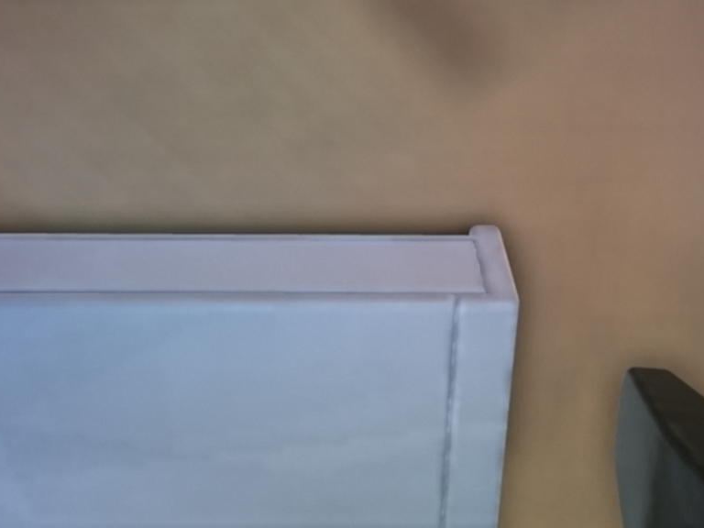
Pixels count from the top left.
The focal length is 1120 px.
the point at (292, 140) observed depth = 10.7 cm.
the point at (507, 366) observed depth = 10.1 cm.
3D distance between the point at (507, 366) and the point at (402, 355) = 1.0 cm.
